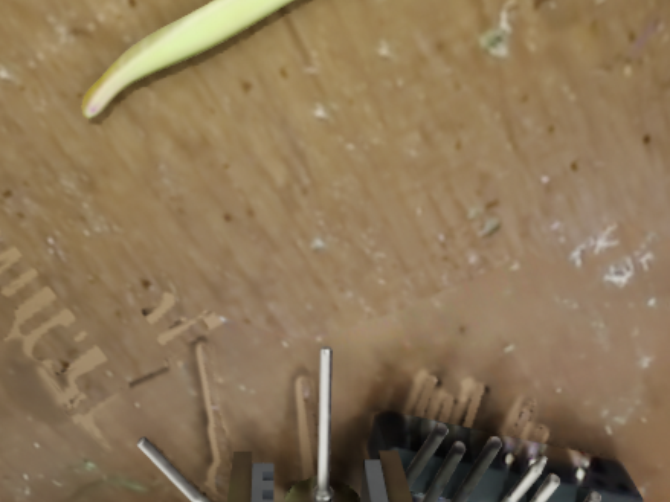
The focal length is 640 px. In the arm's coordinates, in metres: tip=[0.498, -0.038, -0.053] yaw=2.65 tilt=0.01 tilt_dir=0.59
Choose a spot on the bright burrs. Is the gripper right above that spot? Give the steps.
Bright burrs: at (524, 481)
Going straight down, the gripper lands at: (308, 369)
Error right in the image ≈ 0.046 m
Error up in the image ≈ -0.015 m
Image right, in the arm's axes = (cos(yaw), sin(yaw)) = (cos(2.65), sin(2.65)) = (-0.882, 0.472)
Image up, in the arm's axes = (-sin(yaw), cos(yaw)) = (-0.472, -0.882)
Move = error right · image right + error up · image up = 0.046 · (-0.882, 0.472) + (-0.015) · (-0.472, -0.882) = (-0.033, 0.035) m
Goal = tip + move = (0.498, -0.038) + (-0.033, 0.035) = (0.465, -0.003) m
Distance to move = √((-0.033)² + 0.035²) = 0.048 m
Lined up (within 0.02 m)? 0.048 ≥ 0.02, so no
